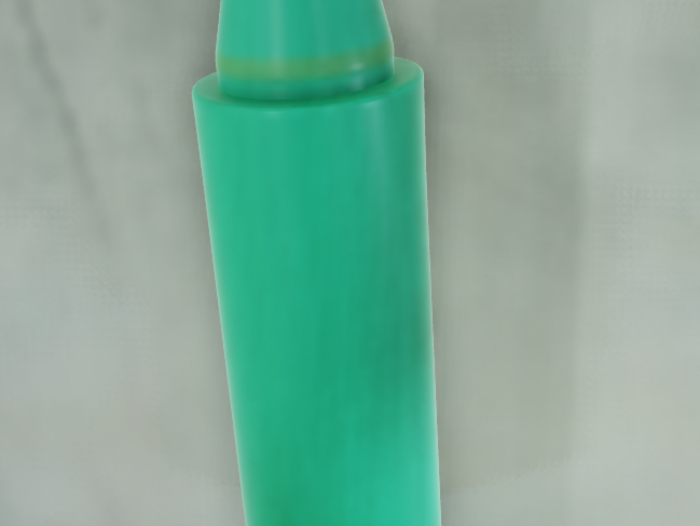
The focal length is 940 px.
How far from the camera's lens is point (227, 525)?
0.346 ft

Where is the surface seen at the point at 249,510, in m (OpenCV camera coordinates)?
(-0.007, 0.018, 0.069)

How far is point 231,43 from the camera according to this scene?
0.056m

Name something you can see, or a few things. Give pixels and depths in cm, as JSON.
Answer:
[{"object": "green marker", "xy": [350, 173], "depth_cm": 5.5}]

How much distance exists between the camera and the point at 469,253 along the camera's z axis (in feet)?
0.305

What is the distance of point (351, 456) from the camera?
0.207ft

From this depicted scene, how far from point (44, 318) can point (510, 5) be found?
0.055m

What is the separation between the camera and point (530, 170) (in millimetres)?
90

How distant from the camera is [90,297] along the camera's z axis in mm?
95

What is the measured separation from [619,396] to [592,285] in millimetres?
13

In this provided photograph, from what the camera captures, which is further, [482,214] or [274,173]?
[482,214]

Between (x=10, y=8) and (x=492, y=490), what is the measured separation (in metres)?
0.069

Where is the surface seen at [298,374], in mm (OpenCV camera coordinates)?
(-3, 7, 61)

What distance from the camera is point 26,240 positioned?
0.305 ft

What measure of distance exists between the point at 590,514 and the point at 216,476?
0.133 feet

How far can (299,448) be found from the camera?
0.063m

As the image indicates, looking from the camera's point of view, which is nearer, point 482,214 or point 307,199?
point 307,199
